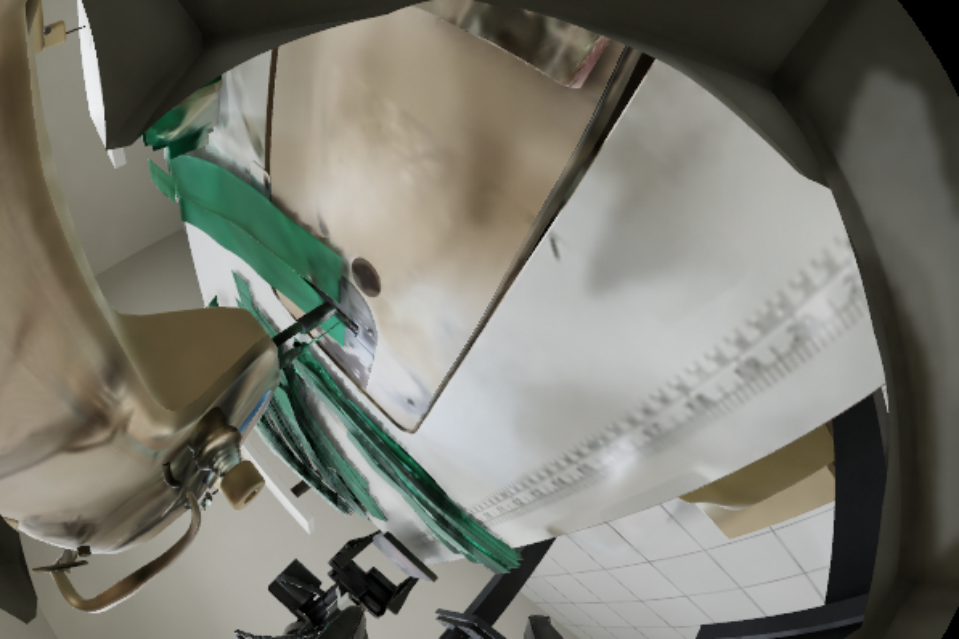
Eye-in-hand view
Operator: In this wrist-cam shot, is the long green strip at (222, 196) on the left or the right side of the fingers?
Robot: The long green strip at (222, 196)? left.
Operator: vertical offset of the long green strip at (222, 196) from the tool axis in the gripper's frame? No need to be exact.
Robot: Shift 15 cm up.
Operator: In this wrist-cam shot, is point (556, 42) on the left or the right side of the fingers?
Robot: Point (556, 42)? right.
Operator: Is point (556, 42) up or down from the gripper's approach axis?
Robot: It's up.
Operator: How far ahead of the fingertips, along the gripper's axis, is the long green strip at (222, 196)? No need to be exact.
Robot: About 23 cm, forward only.
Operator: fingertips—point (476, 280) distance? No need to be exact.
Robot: Estimated at 13 cm.
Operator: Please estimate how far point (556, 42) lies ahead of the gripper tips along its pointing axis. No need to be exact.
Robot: I'd say 3 cm.
